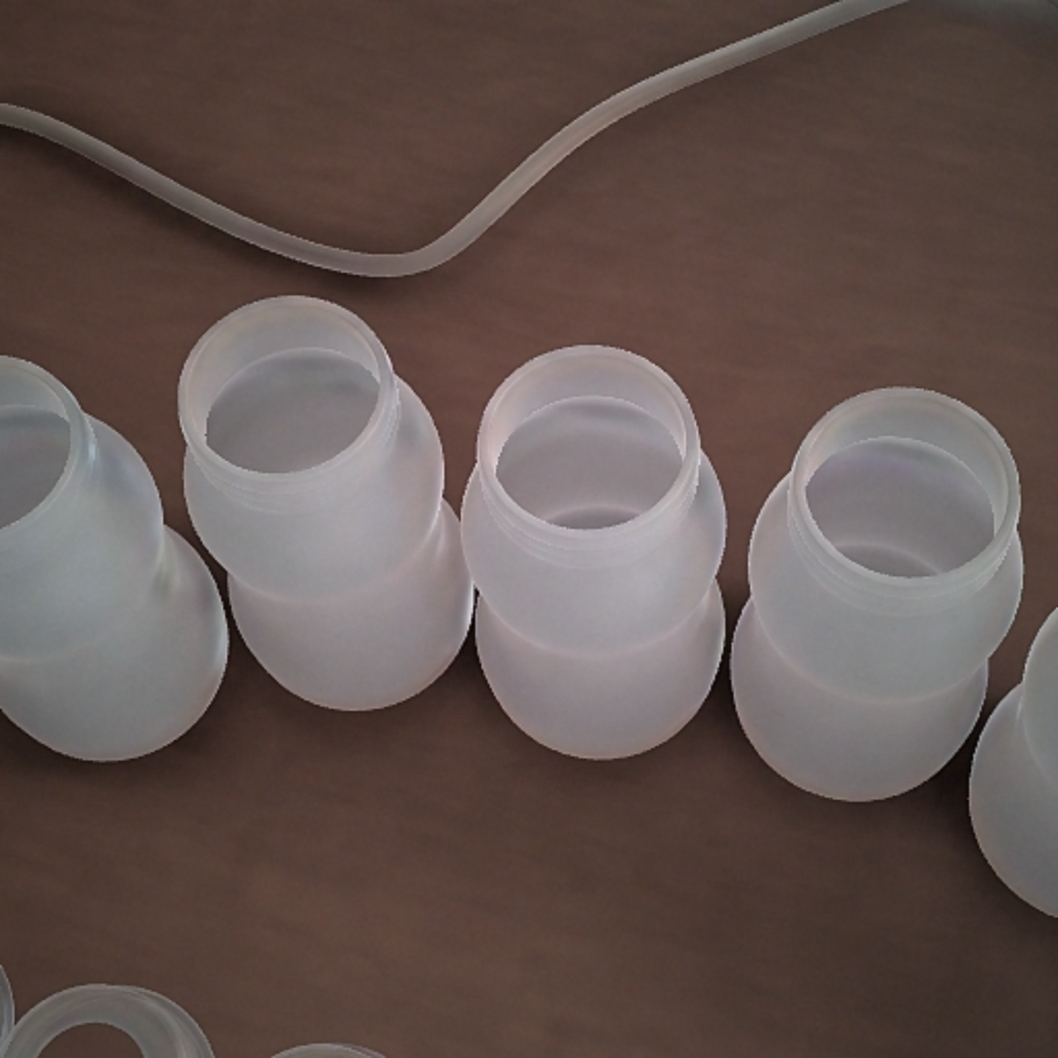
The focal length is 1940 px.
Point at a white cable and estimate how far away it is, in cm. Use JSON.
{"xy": [176, 193], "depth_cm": 47.4}
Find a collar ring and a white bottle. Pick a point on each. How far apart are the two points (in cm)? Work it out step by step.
Collar ring: pixel (29, 1036), depth ≈ 38.1 cm
White bottle: pixel (362, 536), depth ≈ 35.2 cm
Offset across the image ≈ 11.9 cm
Depth offset = 38.1 - 35.2 = 2.9 cm
Total distance = √(offset across the image² + depth offset²) = √(11.9² + 2.9²) = 12.2 cm
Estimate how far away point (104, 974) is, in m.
0.403
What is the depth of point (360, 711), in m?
0.425
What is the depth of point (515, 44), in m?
0.499
